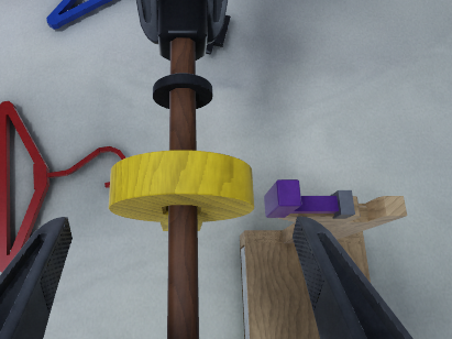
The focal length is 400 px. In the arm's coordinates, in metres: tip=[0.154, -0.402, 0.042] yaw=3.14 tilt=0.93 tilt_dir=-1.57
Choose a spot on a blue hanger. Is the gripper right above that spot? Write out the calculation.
Blue hanger: pixel (63, 13)
Spot straight below the gripper: (183, 232)
Offset right in the picture ~ -0.149 m
Offset up in the picture ~ 0.302 m
Picture right, in the arm's axes = (cos(yaw), sin(yaw)) = (cos(3.14), sin(3.14)) = (-1.000, 0.002)
Picture up, in the arm's axes = (-sin(yaw), cos(yaw)) = (-0.002, -1.000)
Move = offset right * picture right + offset up * picture up = -0.149 * (-1.000, 0.002) + 0.302 * (-0.002, -1.000) = (0.148, -0.302) m
New position = tip + move = (0.154, -0.402) + (0.148, -0.302) = (0.302, -0.704) m
Distance to move = sqrt(0.148**2 + (-0.302)**2) = 0.336 m
Lined up (within 0.02 m)? 0.336 >= 0.02, so no
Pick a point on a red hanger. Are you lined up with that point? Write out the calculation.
Red hanger: pixel (3, 209)
Spot straight below the gripper: (183, 232)
Offset right in the picture ~ -0.185 m
Offset up in the picture ~ 0.060 m
Picture right, in the arm's axes = (cos(yaw), sin(yaw)) = (cos(3.14), sin(3.14)) = (-1.000, 0.002)
Picture up, in the arm's axes = (-sin(yaw), cos(yaw)) = (-0.002, -1.000)
Move = offset right * picture right + offset up * picture up = -0.185 * (-1.000, 0.002) + 0.060 * (-0.002, -1.000) = (0.185, -0.060) m
New position = tip + move = (0.154, -0.402) + (0.185, -0.060) = (0.339, -0.462) m
Distance to move = sqrt(0.185**2 + (-0.060)**2) = 0.194 m
Lined up (within 0.02 m)? 0.194 >= 0.02, so no
